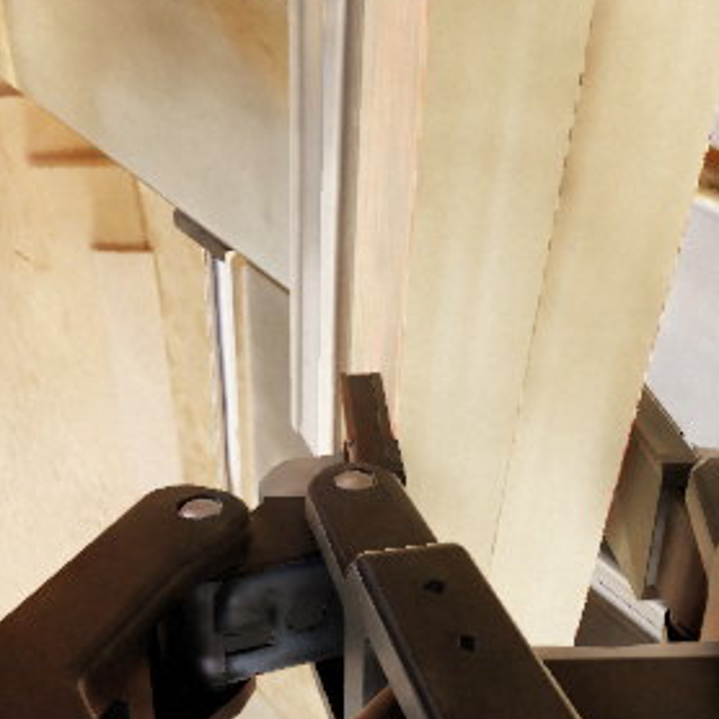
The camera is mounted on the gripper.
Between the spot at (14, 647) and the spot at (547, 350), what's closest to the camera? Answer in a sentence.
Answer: Comparing how far the spot at (14, 647) and the spot at (547, 350) are from the camera, the nearer is the spot at (14, 647).
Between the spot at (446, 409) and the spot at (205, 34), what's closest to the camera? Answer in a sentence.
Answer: Comparing how far the spot at (446, 409) and the spot at (205, 34) are from the camera, the nearer is the spot at (446, 409).
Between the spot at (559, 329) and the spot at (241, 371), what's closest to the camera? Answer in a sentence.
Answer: Comparing how far the spot at (559, 329) and the spot at (241, 371) are from the camera, the nearer is the spot at (559, 329).
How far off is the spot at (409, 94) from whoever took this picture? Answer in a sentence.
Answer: The camera depth at the spot at (409, 94) is 4.9 inches.
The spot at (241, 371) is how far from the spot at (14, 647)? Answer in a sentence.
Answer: distance from the spot at (14, 647) to the spot at (241, 371) is roughly 19.3 inches
